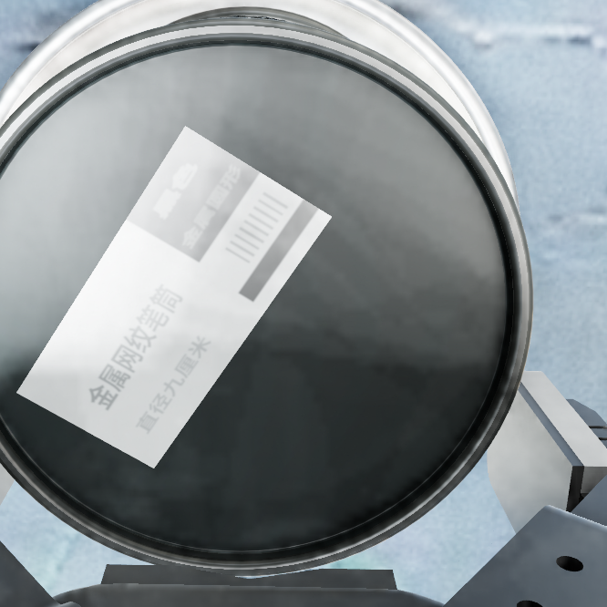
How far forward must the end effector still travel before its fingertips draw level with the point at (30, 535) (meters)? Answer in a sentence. Depth-wise, along the approach, the point at (30, 535) lies in front of the fingers by 0.06 m.
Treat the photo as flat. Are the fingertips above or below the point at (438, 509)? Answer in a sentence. The fingertips appear above the point at (438, 509) in the photo.
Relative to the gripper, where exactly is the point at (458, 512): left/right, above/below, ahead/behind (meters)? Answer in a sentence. To touch the point at (458, 512), the robot must shift its gripper 0.06 m to the right, 0.06 m down and 0.07 m forward.
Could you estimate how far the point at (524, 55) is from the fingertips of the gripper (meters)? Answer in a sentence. The straight-line distance between the gripper tips and the point at (524, 55) is 0.12 m.
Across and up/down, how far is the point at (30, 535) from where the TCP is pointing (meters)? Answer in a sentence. Relative to where the gripper currently aims, the point at (30, 535) lies 0.07 m to the left and 0.07 m down.
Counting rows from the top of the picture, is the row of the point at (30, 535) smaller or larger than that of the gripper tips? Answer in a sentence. The row number is larger for the point at (30, 535).
